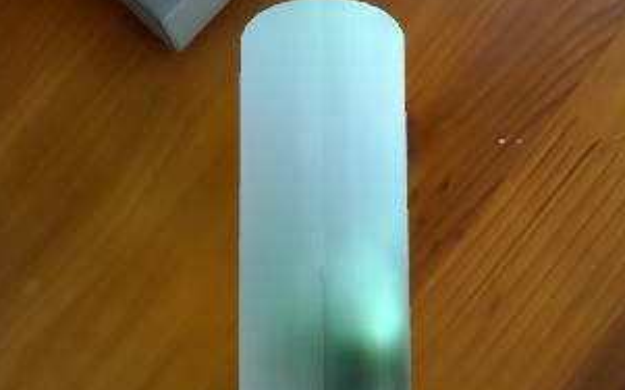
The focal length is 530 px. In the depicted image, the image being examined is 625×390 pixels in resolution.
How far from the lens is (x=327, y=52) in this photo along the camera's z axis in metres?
0.083

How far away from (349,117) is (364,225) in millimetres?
16

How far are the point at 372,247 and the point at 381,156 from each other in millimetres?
14

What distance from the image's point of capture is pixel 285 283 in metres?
0.077

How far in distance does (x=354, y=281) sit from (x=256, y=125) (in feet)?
0.095

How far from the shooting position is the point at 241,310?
0.084 metres

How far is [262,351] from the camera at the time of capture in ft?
0.252

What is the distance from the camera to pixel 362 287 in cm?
7.7

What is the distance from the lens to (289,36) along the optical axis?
85 mm

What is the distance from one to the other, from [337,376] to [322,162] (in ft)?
0.102

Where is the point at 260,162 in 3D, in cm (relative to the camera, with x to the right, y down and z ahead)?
(-0.8, -0.4, 8.3)

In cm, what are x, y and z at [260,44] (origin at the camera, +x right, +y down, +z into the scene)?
(-0.8, -2.3, 8.7)

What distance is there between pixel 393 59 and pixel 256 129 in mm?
25

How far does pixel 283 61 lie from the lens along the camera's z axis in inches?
3.31

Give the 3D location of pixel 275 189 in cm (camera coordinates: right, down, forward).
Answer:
(-0.6, 0.0, 8.0)

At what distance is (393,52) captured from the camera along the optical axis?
3.52 inches

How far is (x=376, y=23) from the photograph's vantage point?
0.286 feet
